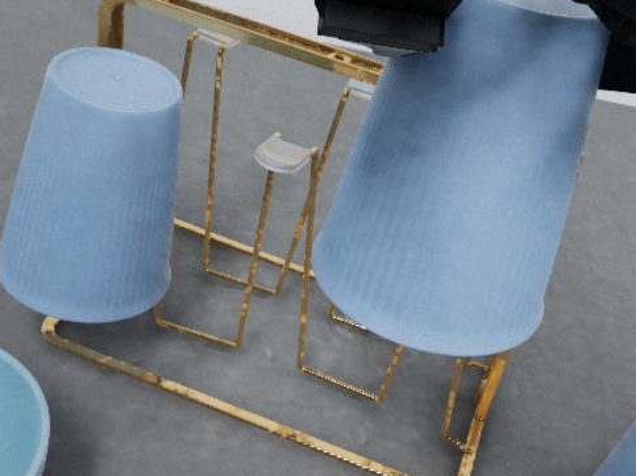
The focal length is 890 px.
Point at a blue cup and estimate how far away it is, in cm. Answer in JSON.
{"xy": [96, 113], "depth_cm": 36.6}
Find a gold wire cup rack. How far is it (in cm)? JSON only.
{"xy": [282, 155], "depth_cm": 37.4}
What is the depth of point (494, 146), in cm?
24.9
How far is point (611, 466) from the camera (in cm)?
38.1
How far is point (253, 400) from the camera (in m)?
0.454
